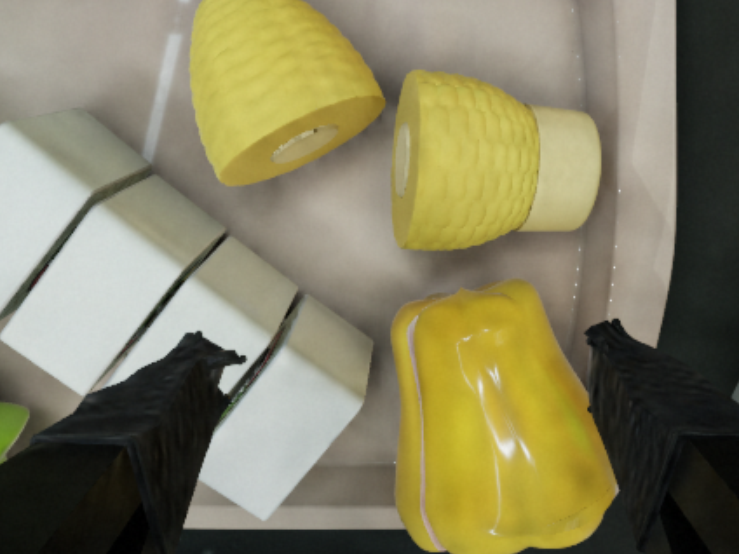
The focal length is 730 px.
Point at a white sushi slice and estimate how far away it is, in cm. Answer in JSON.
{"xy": [138, 225], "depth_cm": 14.6}
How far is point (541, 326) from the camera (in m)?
0.16
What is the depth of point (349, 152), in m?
0.17
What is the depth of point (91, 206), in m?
0.15
